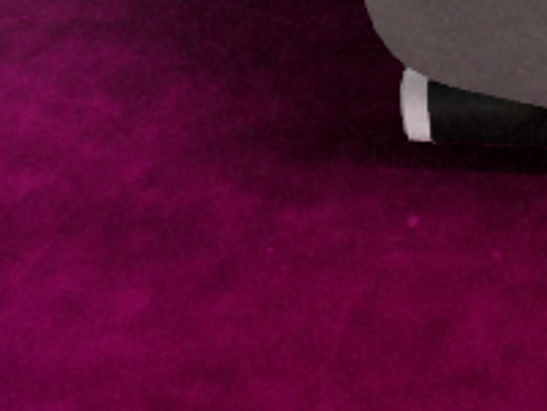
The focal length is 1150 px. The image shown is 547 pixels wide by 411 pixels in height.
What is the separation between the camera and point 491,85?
172 mm

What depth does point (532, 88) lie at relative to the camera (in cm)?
17.1

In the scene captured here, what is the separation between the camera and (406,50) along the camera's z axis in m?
0.169

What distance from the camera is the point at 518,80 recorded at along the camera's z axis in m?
0.170

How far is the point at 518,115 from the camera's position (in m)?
0.180

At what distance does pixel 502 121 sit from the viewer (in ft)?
0.595

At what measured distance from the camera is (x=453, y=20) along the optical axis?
16.1cm
